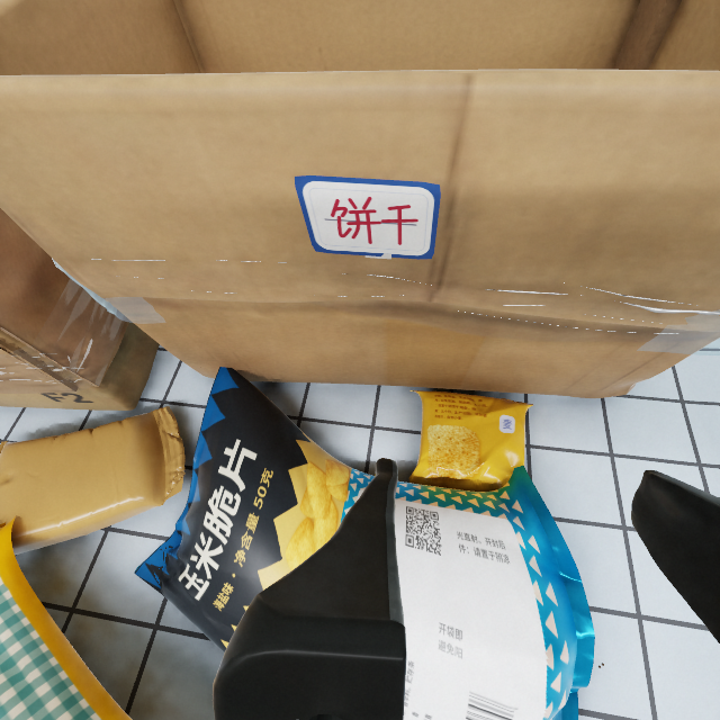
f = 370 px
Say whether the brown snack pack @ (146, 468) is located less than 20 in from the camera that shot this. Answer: Yes
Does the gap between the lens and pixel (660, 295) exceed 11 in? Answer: No
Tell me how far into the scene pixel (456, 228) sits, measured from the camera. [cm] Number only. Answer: 11
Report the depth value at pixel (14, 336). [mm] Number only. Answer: 162
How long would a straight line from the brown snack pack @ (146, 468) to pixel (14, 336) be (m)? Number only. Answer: 0.09
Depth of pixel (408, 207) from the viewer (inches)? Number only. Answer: 4
